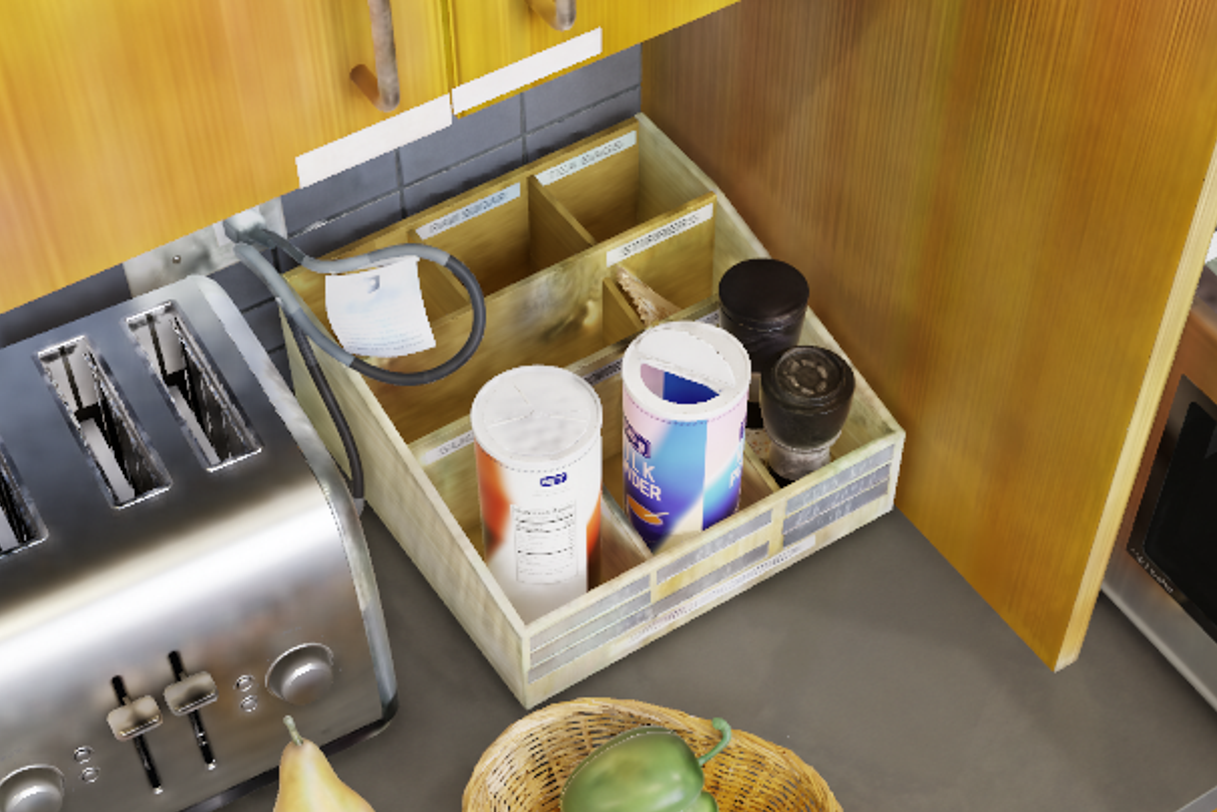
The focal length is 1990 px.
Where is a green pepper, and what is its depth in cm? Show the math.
Position in the image: (607, 810)
Edge pixels: (560, 805), (702, 789)
Span in pixels = sqrt((702 - 560)**2 + (805 - 789)**2) = 143 px
Real span ~ 8.3 cm
Distance = focal length * real span / span in pixels = 1990 * 8.3 / 143 = 115.5 cm
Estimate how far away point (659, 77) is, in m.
1.39
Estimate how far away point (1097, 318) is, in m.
1.07
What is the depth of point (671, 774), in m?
1.14
